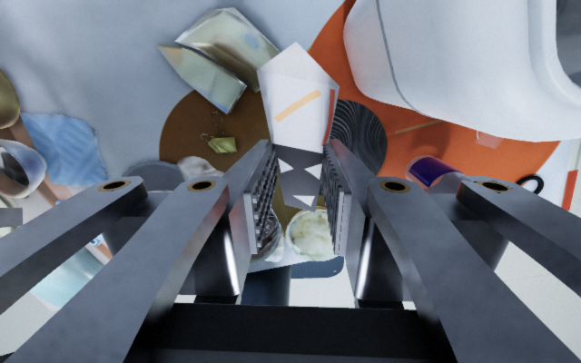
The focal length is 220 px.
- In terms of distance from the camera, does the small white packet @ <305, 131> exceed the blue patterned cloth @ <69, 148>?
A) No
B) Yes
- A
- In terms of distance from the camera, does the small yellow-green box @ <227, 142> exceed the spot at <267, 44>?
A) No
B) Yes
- B
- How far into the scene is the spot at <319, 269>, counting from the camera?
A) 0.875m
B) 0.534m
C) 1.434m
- A
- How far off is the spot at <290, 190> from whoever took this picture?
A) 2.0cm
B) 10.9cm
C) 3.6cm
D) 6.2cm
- B
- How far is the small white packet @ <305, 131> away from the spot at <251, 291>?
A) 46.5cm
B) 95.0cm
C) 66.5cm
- A
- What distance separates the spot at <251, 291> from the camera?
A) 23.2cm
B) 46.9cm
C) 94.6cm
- B
